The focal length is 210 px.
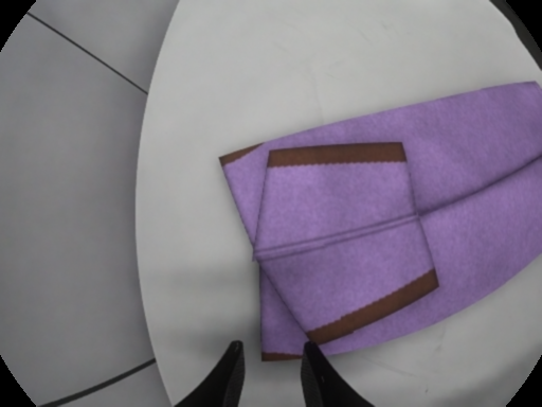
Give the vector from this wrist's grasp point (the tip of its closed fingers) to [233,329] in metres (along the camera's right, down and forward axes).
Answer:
(-0.032, 0.025, 0.060)

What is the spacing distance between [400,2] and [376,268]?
1.019ft

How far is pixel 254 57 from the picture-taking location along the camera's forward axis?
0.611 ft

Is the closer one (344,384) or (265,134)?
(344,384)

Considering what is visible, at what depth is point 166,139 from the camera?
0.202 meters

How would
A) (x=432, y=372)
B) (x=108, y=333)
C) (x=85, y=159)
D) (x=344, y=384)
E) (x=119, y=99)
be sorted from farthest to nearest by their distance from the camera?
(x=119, y=99), (x=85, y=159), (x=108, y=333), (x=432, y=372), (x=344, y=384)

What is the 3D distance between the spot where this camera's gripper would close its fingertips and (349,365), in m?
0.079

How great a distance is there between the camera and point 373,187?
125 millimetres

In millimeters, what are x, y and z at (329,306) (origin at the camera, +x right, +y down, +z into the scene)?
(38, 66, 122)

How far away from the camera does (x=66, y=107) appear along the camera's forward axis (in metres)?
0.145

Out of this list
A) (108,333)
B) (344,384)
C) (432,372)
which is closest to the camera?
(344,384)

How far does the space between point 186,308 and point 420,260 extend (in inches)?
7.47

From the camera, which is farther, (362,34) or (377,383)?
(362,34)

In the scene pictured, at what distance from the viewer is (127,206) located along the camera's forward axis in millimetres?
228

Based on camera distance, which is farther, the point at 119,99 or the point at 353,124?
the point at 119,99

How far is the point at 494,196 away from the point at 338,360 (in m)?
0.170

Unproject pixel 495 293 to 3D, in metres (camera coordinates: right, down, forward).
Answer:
(0.182, 0.072, 0.092)

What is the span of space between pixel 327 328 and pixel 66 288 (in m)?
0.228

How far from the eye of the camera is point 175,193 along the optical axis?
187 millimetres

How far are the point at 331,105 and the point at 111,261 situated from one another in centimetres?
26.9

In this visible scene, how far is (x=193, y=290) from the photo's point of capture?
167 mm

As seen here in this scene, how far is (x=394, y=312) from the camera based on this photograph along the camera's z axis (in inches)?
4.28

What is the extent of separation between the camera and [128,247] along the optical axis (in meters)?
0.215

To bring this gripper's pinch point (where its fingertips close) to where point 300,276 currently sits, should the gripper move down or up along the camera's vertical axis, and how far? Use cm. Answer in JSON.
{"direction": "up", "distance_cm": 3.1}

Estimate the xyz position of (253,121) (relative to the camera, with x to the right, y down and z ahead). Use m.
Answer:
(-0.015, -0.070, 0.173)

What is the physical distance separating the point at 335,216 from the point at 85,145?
0.879 feet

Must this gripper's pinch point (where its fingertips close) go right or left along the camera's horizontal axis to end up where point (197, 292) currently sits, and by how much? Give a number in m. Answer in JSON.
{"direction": "left", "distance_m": 0.064}
